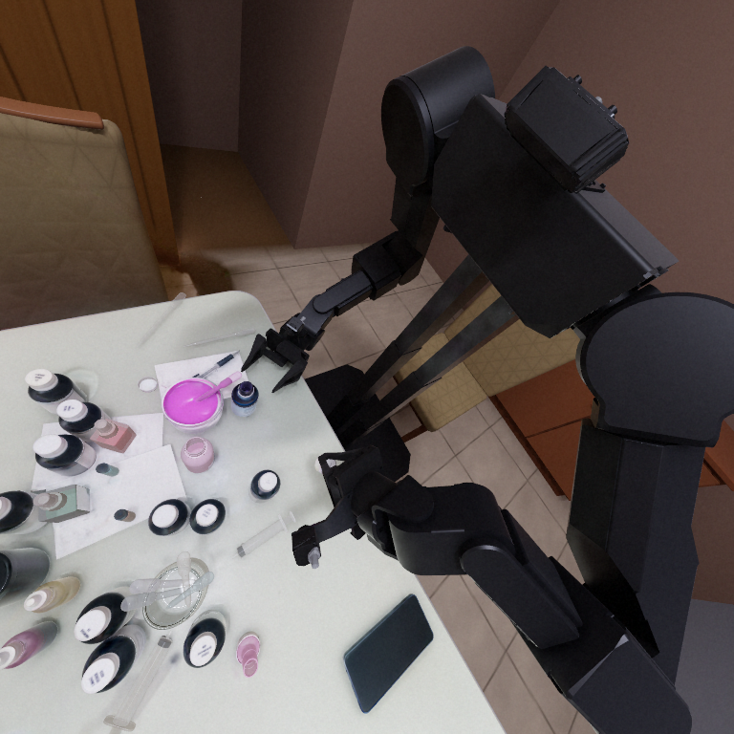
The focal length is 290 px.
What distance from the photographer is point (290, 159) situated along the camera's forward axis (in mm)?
1795

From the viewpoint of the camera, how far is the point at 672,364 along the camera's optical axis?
251 millimetres

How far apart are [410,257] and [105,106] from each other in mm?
1225

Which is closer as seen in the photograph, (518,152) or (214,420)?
(518,152)

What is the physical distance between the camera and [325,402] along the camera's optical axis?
134.0cm

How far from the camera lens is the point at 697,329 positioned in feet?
0.792

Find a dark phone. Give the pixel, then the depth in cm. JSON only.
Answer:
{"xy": [403, 632], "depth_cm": 51.3}

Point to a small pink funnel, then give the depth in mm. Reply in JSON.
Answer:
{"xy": [248, 666], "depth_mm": 393}

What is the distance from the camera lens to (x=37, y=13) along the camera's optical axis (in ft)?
2.578

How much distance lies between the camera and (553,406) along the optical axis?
1750 millimetres

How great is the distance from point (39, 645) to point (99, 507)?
15.5 cm

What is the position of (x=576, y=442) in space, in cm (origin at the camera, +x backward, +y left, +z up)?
(-170.5, -124.4, -44.5)

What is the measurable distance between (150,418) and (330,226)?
1925 millimetres

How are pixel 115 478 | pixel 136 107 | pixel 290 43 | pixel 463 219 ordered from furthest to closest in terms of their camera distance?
1. pixel 290 43
2. pixel 136 107
3. pixel 115 478
4. pixel 463 219

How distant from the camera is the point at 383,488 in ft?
1.063

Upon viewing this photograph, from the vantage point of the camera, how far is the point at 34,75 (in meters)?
0.869

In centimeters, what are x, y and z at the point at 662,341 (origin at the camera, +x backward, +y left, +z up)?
(-25.3, -26.0, 2.2)

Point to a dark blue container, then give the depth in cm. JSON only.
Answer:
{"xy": [245, 405], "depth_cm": 53.6}

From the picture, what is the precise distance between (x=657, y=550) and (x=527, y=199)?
37.0 cm

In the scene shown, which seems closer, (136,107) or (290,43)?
(136,107)
